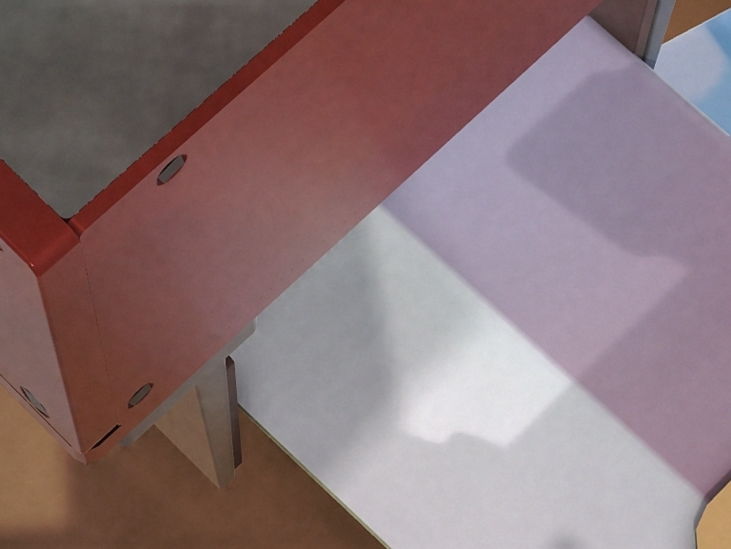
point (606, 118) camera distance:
477 millimetres
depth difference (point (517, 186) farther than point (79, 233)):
168 millimetres
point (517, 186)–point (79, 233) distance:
177 millimetres
